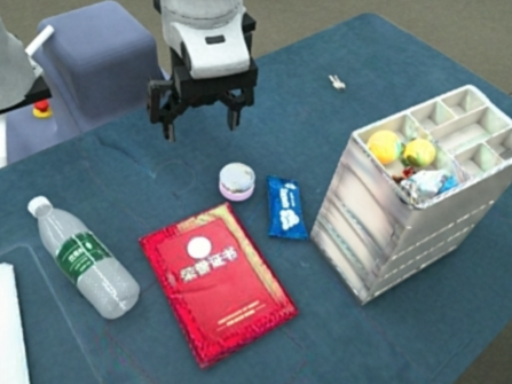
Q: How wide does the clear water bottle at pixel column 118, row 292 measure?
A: roughly 2.5 inches
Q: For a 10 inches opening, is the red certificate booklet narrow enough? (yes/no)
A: yes
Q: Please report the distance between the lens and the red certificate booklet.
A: roughly 25.6 inches
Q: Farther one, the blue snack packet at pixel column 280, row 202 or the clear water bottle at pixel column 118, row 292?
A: the blue snack packet
